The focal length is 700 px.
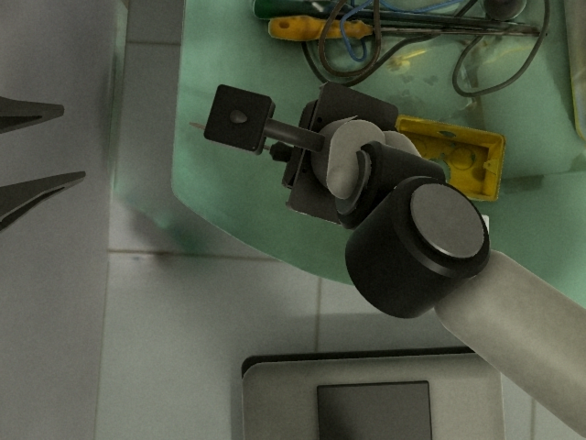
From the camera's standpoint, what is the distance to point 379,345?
57.36 inches

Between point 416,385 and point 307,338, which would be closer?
point 416,385

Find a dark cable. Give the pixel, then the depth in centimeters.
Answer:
(484,93), 66.9 centimeters

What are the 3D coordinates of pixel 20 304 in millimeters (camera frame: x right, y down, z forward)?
(-408, 127, 1053)

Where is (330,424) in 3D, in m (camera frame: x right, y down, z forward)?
(0.067, 0.361, 1.241)

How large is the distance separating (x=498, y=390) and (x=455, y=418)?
9.2cm

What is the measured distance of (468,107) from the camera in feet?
2.346

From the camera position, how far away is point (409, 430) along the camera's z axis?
1237 millimetres

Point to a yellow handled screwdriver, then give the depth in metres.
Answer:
[302,28], 0.701 metres

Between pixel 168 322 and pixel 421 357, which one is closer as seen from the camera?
pixel 421 357

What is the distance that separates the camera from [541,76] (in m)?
0.716

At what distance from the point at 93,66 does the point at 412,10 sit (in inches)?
30.86

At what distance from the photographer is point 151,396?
1461 millimetres

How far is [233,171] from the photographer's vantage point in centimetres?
71.7

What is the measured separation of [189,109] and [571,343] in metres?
0.468

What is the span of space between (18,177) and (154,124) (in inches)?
20.32

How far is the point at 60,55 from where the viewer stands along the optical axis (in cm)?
115.4

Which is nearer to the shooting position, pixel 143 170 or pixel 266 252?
pixel 266 252

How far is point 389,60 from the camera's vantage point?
72.1cm
